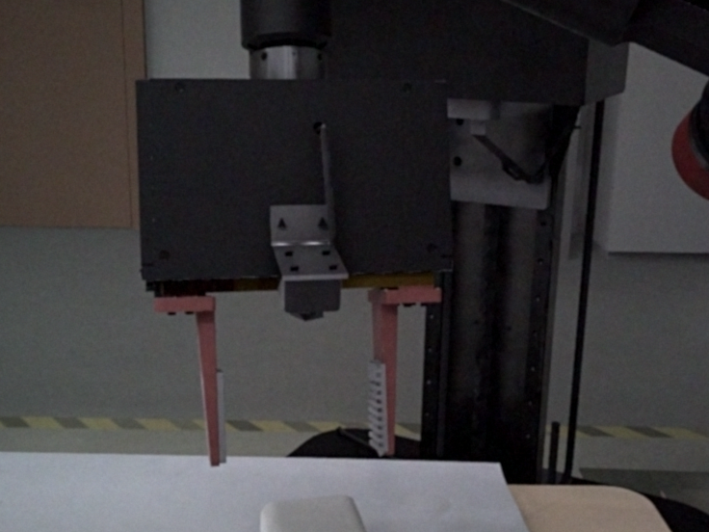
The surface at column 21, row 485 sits 51.1 cm from the camera.
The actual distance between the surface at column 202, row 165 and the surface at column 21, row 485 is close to 23.4 cm.
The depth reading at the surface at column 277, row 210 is 40.3 cm.
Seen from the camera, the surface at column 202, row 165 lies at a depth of 39.8 cm.
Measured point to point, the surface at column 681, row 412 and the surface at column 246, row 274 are 200.4 cm apart.
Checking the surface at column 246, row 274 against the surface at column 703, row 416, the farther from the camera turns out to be the surface at column 703, row 416.
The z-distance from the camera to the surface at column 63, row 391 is 223.6 cm.
